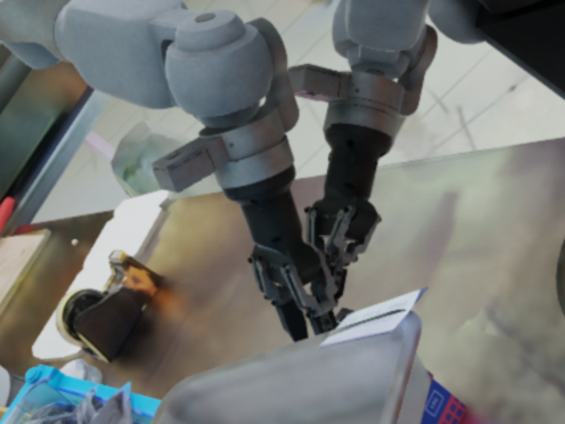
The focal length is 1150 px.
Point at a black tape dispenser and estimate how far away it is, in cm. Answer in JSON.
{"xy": [79, 327], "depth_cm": 171.3}
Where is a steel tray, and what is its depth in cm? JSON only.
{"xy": [346, 408], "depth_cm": 68.3}
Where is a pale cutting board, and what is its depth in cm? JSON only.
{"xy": [8, 259], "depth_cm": 237.5}
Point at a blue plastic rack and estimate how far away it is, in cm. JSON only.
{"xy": [32, 395], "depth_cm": 102.8}
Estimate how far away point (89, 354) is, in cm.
177.8
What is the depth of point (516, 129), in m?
2.87
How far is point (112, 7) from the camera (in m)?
1.10
